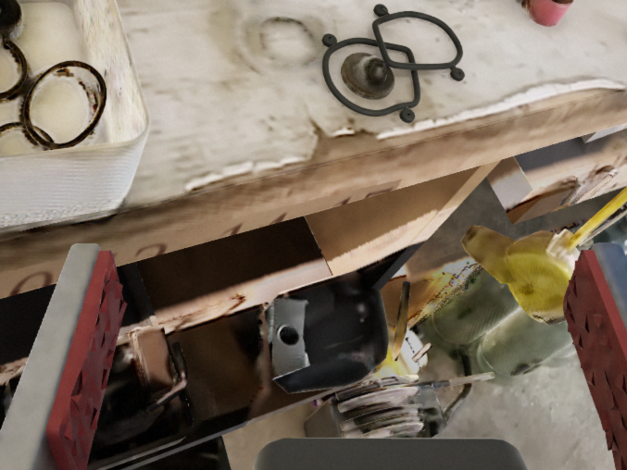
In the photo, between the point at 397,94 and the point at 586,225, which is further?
the point at 586,225

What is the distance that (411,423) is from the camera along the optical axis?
3.450ft

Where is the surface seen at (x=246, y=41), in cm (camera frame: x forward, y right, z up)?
(28.2, -2.5, 7.3)

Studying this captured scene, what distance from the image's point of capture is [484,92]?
0.309 m

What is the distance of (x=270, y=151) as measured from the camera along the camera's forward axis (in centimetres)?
26.1

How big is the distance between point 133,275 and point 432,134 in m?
0.407

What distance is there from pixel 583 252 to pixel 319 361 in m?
0.508

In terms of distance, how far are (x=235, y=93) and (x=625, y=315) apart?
0.174m

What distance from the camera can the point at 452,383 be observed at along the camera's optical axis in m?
1.107

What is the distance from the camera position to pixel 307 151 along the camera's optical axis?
26.6cm

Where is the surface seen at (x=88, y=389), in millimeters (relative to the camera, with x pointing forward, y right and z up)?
(126, -37, -26)

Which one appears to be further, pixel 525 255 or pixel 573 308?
pixel 525 255

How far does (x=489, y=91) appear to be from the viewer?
0.311 metres

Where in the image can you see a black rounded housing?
(352, 333)

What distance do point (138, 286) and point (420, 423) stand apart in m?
0.550

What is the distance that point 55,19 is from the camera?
0.256 m

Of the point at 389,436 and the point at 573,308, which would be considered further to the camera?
the point at 389,436

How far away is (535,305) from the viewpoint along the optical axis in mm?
479
